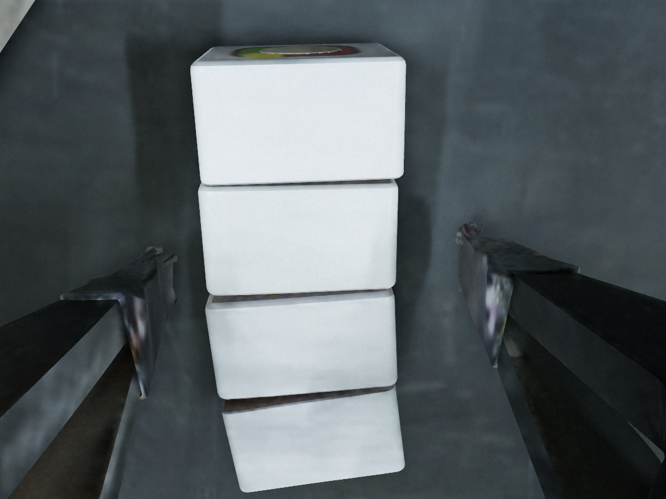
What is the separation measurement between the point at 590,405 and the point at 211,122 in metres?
0.084

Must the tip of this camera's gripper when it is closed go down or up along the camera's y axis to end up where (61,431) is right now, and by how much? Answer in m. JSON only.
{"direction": "down", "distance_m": 0.031}

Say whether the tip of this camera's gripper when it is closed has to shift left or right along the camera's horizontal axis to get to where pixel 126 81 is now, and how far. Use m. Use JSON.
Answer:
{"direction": "left", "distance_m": 0.042}

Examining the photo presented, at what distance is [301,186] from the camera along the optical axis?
122mm

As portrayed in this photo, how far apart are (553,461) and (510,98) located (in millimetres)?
82

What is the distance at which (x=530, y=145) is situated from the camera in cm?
15.9

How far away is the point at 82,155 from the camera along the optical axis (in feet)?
0.503

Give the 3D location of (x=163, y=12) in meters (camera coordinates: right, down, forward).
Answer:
(-0.036, -0.051, 0.143)

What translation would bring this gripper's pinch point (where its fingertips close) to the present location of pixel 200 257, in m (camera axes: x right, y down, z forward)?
(-0.029, 0.001, 0.014)

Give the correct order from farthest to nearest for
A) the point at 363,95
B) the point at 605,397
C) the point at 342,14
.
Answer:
the point at 342,14
the point at 363,95
the point at 605,397

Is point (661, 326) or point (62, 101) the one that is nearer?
point (661, 326)

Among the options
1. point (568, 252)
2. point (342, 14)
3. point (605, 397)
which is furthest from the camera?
point (568, 252)

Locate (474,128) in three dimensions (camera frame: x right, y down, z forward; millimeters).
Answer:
(33, -28, 157)

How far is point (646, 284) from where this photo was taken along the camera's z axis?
175 millimetres

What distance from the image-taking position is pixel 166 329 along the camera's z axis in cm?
17.1

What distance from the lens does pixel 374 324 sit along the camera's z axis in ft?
0.433

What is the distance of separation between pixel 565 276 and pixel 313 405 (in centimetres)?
5.6

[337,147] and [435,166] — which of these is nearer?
[337,147]

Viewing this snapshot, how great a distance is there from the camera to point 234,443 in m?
0.141

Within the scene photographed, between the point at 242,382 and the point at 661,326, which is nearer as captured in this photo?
the point at 661,326

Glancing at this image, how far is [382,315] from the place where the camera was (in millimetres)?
131

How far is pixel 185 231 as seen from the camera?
0.161 m

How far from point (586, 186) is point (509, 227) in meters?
0.021

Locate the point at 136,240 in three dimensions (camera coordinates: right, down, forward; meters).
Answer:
(-0.048, -0.002, 0.162)

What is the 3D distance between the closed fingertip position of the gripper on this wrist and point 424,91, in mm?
44

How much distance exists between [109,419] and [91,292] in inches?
0.91

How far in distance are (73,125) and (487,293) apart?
98 mm
